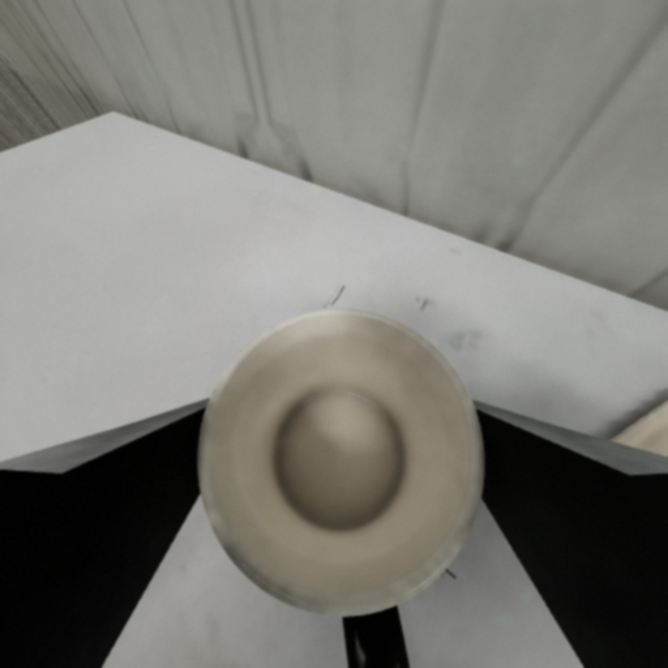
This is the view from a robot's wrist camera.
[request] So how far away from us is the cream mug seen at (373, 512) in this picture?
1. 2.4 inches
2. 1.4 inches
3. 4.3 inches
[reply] 3
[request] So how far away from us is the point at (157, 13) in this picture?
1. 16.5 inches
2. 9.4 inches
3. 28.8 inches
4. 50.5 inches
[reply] 2
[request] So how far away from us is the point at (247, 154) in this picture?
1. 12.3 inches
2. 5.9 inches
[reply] 1
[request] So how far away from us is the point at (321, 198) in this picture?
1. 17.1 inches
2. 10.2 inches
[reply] 2
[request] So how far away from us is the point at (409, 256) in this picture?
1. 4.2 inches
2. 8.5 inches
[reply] 2
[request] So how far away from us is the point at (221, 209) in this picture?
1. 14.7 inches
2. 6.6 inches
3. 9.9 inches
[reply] 3
